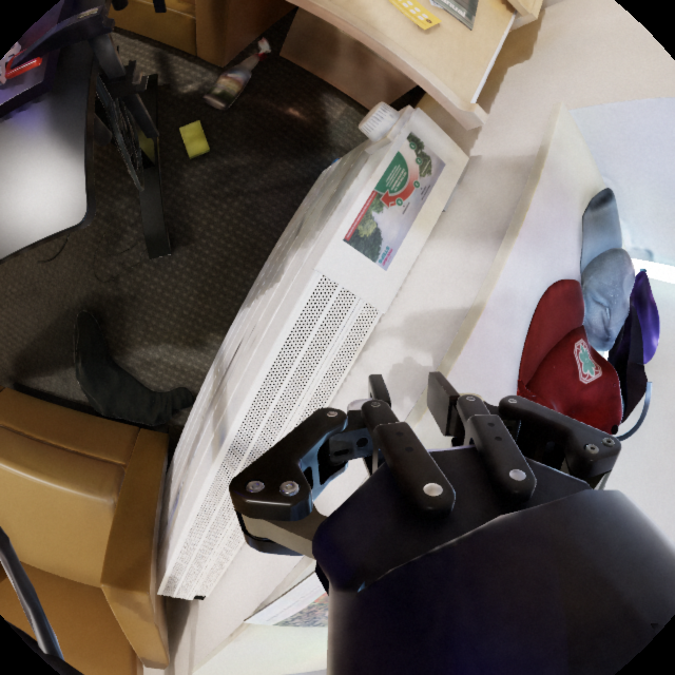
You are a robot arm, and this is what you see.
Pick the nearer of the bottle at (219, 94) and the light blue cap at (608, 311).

Should be the light blue cap.

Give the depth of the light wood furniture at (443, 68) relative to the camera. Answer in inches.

That's 10.1 inches.

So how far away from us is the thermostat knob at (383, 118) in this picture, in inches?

Depth: 13.9 inches.

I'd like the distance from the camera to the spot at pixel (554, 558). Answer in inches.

0.9 inches or so.

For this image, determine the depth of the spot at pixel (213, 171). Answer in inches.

It's 30.7 inches away.

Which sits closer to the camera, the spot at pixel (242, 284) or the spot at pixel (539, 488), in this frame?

Pretty sure it's the spot at pixel (539, 488).

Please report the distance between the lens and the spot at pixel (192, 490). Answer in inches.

Roughly 16.8 inches from the viewpoint.

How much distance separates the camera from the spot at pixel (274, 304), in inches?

Depth: 18.1 inches.

